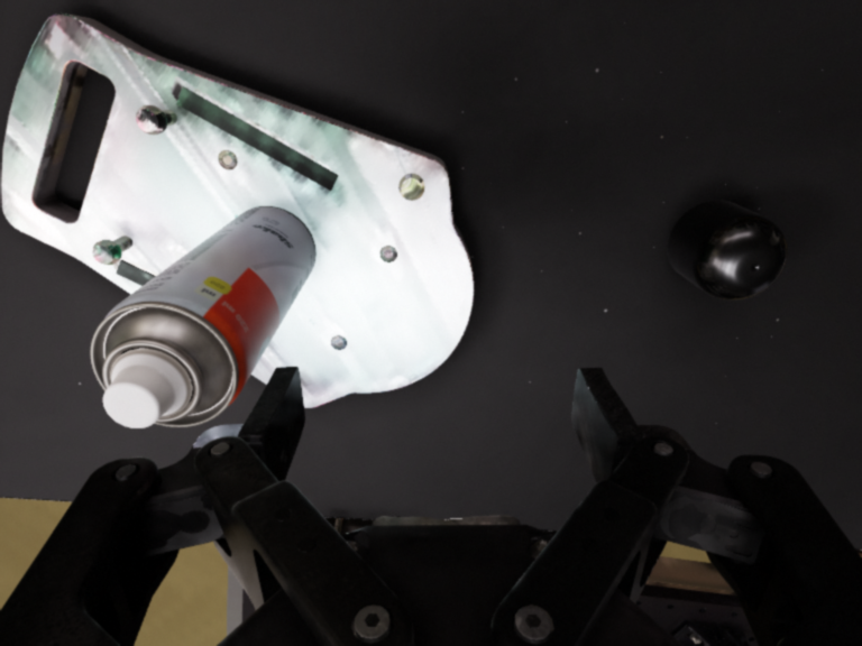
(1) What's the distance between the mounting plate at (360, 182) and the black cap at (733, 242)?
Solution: roughly 21.0 centimetres
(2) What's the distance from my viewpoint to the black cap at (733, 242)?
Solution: roughly 28.3 centimetres
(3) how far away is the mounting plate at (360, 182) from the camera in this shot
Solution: roughly 29.3 centimetres
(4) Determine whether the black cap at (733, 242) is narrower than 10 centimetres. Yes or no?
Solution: yes
